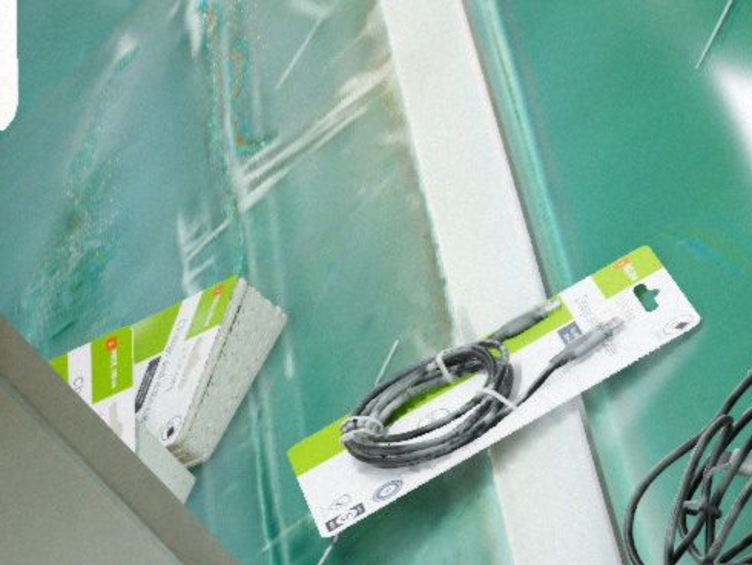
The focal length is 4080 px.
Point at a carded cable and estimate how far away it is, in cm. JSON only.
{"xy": [468, 403], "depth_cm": 169.0}
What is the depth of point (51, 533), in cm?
107.8
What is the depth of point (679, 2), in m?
1.94
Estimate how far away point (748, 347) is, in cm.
164.3
